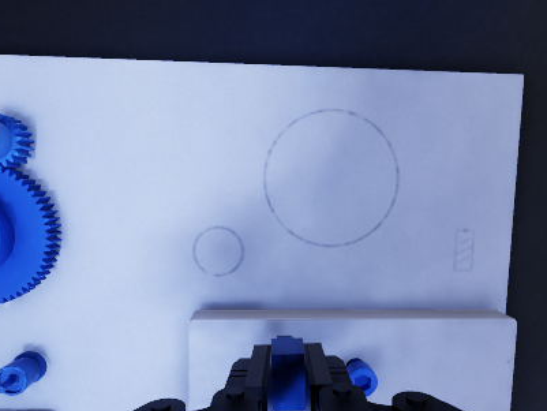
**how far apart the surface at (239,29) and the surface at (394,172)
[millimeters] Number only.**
96

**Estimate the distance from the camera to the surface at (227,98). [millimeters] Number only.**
187

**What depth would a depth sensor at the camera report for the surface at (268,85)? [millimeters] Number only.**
187

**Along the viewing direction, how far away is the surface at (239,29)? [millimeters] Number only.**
193

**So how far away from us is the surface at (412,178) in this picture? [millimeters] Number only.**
189

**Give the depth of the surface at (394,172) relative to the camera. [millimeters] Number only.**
189

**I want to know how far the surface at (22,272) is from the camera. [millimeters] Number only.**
177

